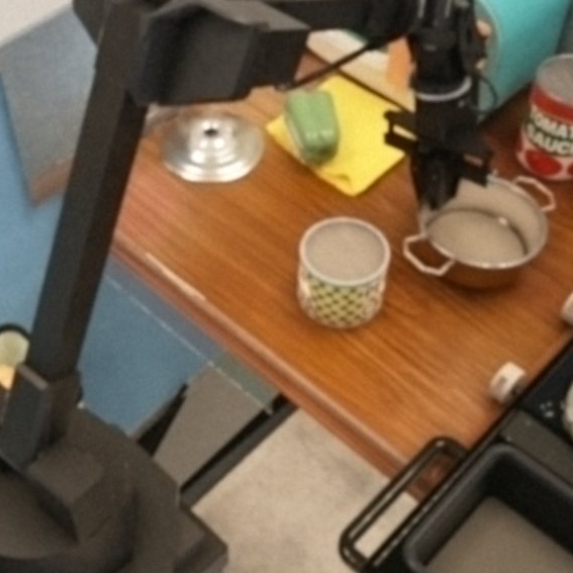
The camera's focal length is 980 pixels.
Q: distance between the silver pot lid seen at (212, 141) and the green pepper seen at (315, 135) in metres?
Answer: 0.091
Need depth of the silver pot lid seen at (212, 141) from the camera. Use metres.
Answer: 0.840
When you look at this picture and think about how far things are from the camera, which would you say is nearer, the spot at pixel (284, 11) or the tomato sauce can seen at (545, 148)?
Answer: spot at pixel (284, 11)
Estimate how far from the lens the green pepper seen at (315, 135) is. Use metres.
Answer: 0.815
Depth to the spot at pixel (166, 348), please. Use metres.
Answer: 1.132
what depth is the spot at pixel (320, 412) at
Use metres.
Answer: 0.709
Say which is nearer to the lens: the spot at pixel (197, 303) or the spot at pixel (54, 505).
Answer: spot at pixel (54, 505)
